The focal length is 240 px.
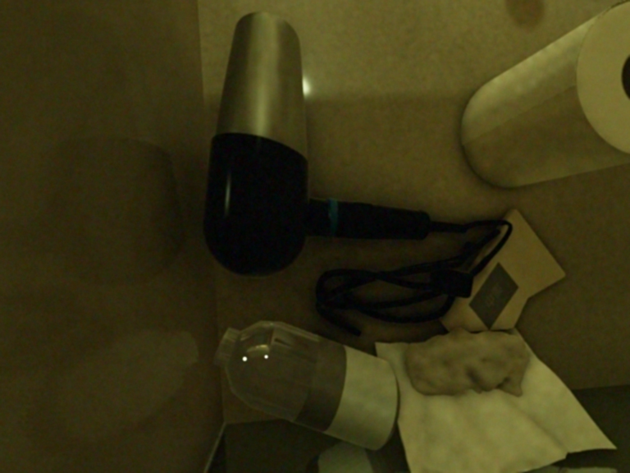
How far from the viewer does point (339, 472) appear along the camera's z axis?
17.7 centimetres

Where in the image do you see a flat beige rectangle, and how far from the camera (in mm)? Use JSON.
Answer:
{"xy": [491, 291], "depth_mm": 234}

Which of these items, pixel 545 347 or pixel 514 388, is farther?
pixel 545 347

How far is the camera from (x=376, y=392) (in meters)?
0.178

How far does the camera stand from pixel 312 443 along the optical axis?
0.665ft

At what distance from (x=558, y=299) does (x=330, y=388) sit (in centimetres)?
25.4

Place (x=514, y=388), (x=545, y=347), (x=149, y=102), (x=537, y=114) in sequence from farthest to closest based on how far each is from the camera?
(x=545, y=347) → (x=514, y=388) → (x=537, y=114) → (x=149, y=102)

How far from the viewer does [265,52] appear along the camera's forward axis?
0.533 ft

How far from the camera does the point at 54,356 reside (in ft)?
0.259

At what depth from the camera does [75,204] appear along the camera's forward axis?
0.293 ft

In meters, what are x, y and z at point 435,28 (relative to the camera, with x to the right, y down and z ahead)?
(0.117, -0.203, 0.235)

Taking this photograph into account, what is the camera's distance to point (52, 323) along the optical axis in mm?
79

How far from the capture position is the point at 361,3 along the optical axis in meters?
0.230

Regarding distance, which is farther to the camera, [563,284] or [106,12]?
[563,284]

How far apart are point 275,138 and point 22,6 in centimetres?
10.5

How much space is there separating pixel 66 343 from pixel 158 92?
5.60 inches

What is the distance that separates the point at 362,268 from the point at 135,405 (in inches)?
7.29

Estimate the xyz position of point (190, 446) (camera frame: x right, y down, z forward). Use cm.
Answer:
(-8.5, 14.3, 16.4)
